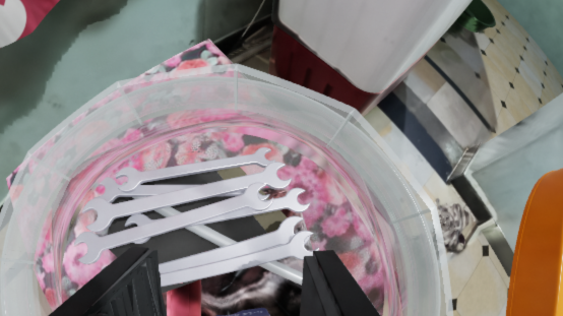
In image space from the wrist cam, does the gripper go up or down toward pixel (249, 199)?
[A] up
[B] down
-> A
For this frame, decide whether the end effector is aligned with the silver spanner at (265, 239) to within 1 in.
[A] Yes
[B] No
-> A
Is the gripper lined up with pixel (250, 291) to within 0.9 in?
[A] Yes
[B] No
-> B
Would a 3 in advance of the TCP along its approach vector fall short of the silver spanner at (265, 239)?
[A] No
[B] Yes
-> A
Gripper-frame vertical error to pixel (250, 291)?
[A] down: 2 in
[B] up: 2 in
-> A
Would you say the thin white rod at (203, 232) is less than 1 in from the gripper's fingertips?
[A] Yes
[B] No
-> B
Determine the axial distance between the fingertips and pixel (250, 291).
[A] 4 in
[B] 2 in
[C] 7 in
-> A
